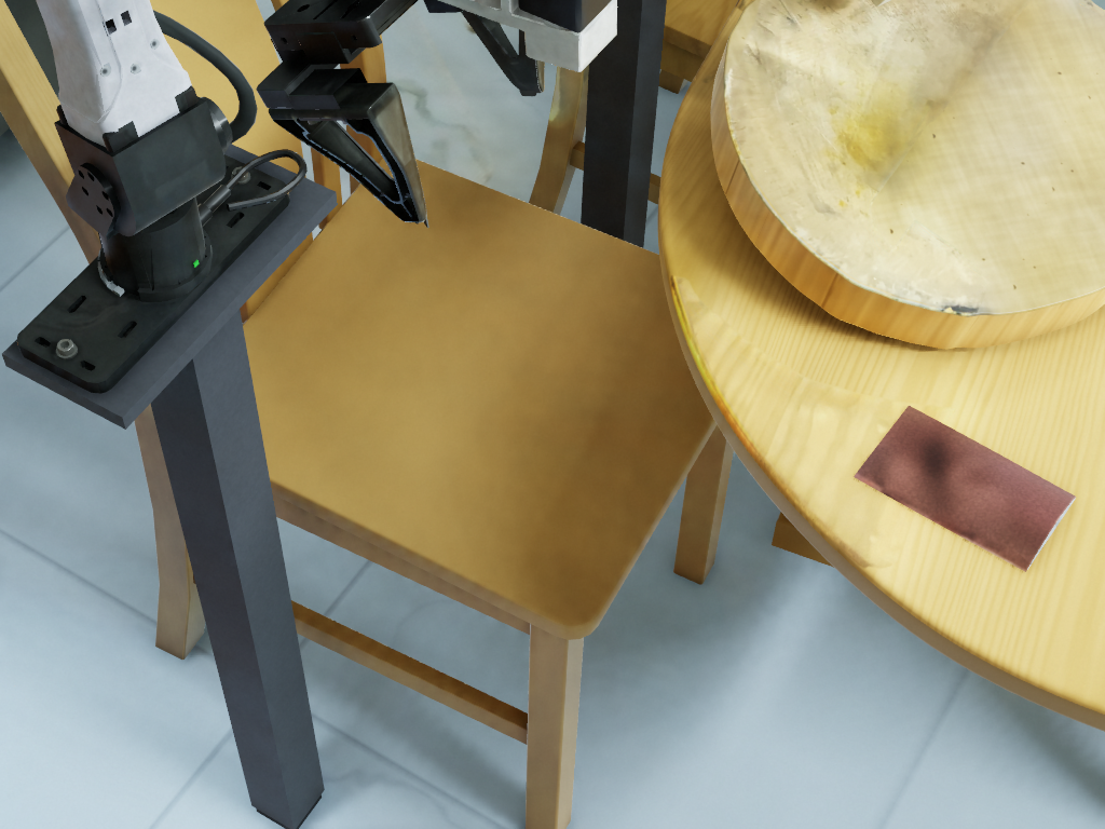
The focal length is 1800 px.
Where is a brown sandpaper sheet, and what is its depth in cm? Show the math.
Position in the image: (974, 491)
Edge pixels: (880, 440), (1051, 534)
Apparent size = √((1051 − 880)² + (534 − 440)²) = 195 px
True size ≈ 11.7 cm
Depth = focal length × true size ÷ apparent size = 1800 × 11.7 ÷ 195 = 108.0 cm
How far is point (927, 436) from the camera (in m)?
1.10
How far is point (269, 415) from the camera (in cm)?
152.2
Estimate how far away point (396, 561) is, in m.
1.50
